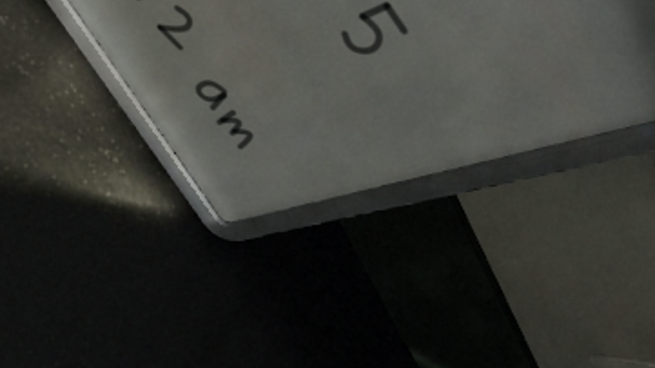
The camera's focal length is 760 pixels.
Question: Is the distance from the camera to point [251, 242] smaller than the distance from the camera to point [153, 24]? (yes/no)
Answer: No.

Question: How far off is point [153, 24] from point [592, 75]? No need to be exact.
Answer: 21 centimeters.

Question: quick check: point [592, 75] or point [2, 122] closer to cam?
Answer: Point [592, 75].

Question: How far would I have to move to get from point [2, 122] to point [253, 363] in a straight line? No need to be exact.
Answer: 21 centimeters.

